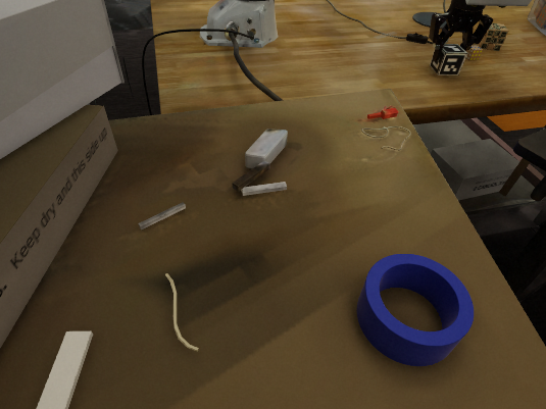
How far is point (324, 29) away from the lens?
1159 mm

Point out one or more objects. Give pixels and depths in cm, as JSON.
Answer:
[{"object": "whitish block", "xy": [273, 142], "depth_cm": 56.9}]

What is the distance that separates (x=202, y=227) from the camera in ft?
1.581

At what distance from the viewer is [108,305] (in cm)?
39.9

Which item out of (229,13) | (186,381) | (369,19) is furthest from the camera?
(369,19)

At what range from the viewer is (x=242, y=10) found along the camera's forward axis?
994mm

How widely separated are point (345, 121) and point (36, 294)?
52.8 cm

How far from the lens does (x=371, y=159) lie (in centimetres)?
59.6

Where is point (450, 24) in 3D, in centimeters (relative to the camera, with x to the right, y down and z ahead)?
(41.4, -41.9, 88.3)

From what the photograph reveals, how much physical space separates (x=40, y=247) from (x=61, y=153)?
11.5cm

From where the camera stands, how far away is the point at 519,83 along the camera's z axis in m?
0.946

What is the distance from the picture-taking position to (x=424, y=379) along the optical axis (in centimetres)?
35.3

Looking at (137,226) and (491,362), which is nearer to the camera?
(491,362)

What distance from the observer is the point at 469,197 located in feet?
4.972

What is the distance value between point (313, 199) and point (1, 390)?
39.6cm

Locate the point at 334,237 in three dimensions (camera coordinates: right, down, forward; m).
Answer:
(0.078, 0.042, 0.478)

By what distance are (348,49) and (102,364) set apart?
3.224 ft

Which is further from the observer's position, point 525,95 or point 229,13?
point 229,13
